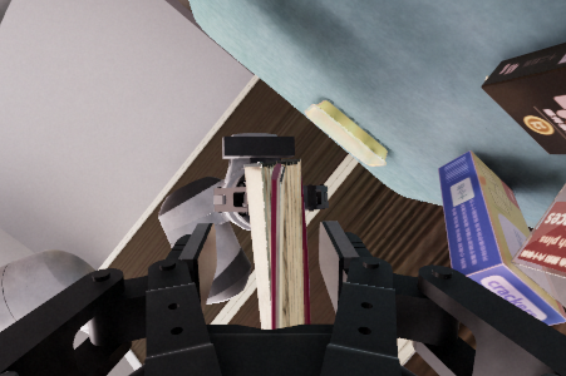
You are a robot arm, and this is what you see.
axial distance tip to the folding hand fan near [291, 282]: 76mm
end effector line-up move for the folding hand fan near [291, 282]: 18mm right / 59mm down
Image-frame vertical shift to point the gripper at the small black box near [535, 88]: up
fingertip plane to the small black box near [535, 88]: 140mm
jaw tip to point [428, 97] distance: 377mm
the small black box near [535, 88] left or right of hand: right
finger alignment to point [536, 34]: 196mm right / 104mm up
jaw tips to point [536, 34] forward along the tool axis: 147mm
